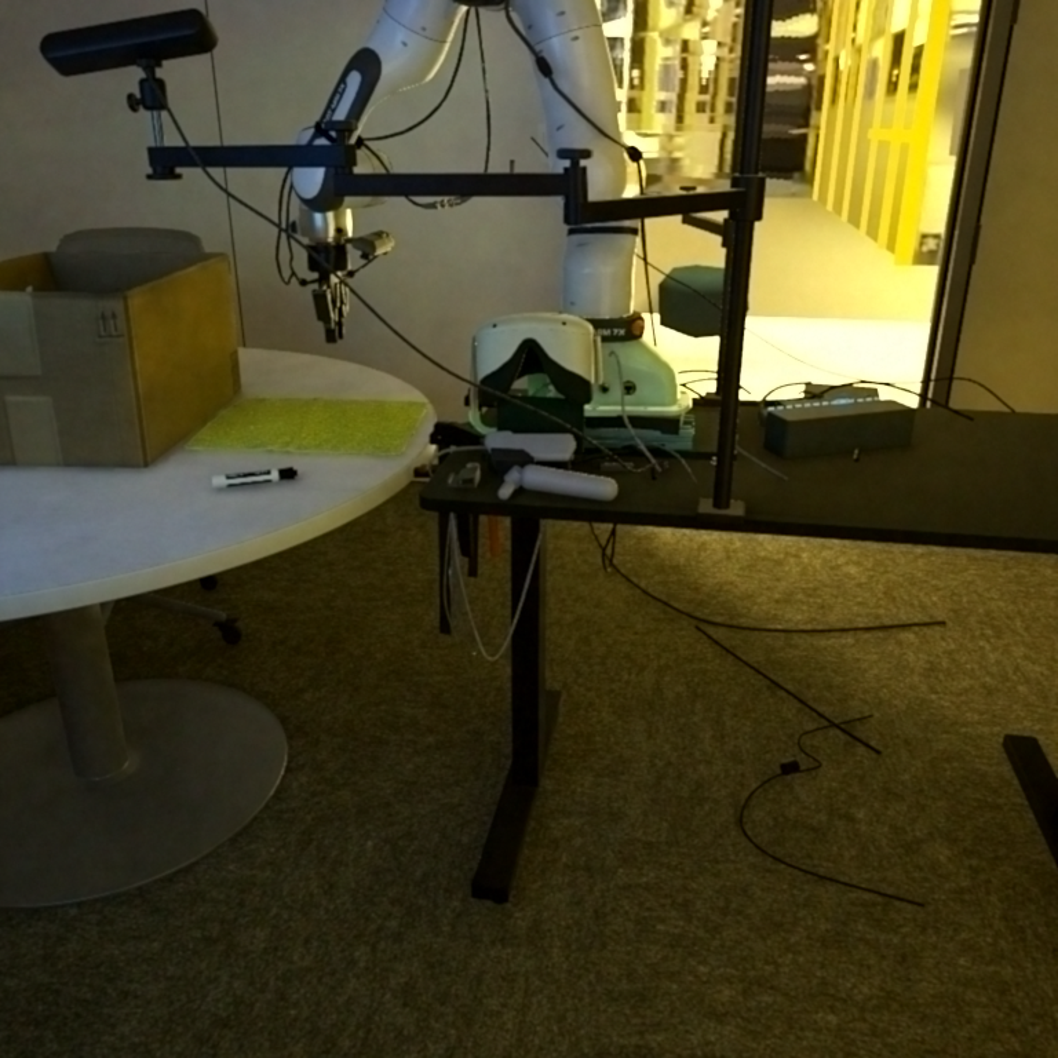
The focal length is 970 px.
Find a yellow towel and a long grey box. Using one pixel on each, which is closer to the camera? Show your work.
Yellow towel: at (345, 424), depth ≈ 168.6 cm
Long grey box: at (868, 426), depth ≈ 149.3 cm
Depths: 149.3 < 168.6
Closer to the camera: long grey box
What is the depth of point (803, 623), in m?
2.552
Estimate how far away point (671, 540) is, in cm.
305.6
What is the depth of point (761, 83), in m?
1.057
